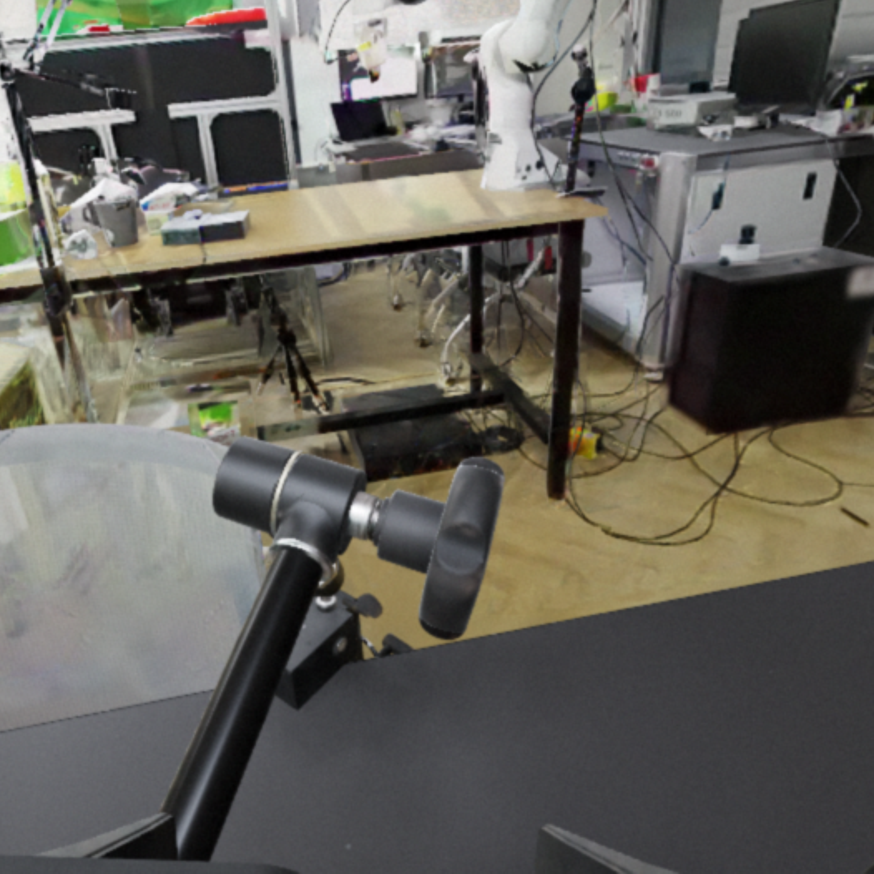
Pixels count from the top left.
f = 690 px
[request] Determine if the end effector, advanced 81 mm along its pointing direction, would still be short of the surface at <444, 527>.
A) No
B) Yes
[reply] B
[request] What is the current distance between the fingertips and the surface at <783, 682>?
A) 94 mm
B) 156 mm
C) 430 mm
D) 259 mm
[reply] C
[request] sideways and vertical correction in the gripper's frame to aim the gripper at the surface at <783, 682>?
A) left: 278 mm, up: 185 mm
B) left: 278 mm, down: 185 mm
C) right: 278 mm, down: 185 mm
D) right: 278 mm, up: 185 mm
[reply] C
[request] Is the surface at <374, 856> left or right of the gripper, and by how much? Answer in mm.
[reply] Right: 11 mm
